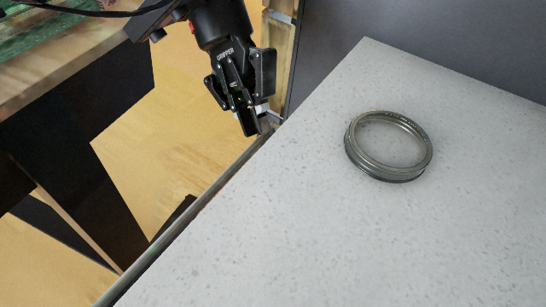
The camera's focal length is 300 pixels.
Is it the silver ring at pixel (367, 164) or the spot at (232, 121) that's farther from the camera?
The spot at (232, 121) is deeper.
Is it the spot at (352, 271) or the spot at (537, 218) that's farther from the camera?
The spot at (537, 218) is deeper.
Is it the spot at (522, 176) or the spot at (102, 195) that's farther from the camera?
The spot at (102, 195) is deeper.
